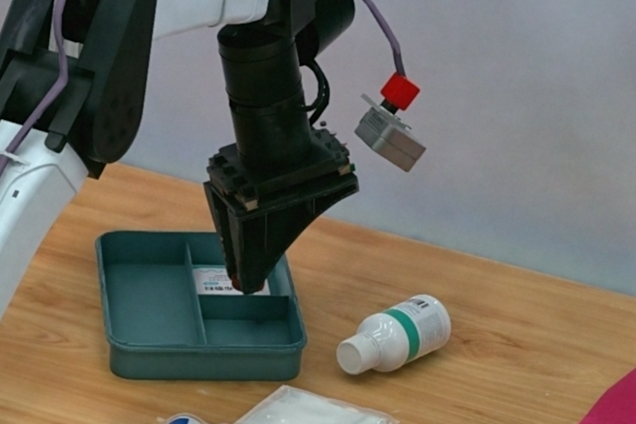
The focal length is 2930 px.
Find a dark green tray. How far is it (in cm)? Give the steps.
Position in the image: (249, 342)
Edge pixels: (102, 305), (299, 307)
Size in pixels = sqrt((299 - 102)^2 + (307 - 305)^2) = 197 px
True size: about 16.3 cm
Depth = focal length * true size / size in pixels = 2930 * 16.3 / 197 = 242.4 cm
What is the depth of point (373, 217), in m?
2.556
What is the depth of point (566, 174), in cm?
245.2
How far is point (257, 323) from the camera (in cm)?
233.7
